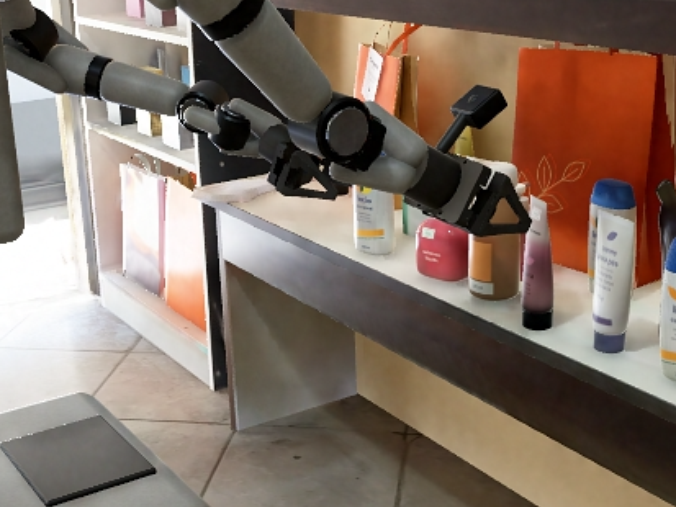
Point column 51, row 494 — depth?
Around 142 centimeters.
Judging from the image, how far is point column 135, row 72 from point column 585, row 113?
Around 64 centimeters.
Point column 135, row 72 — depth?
Around 161 centimeters.
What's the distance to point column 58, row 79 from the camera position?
Around 161 centimeters.
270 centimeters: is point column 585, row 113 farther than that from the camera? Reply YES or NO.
NO.
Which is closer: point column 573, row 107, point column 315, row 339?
Point column 573, row 107.
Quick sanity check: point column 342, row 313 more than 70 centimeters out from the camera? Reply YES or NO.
YES.
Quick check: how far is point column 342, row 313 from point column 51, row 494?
Around 47 centimeters.
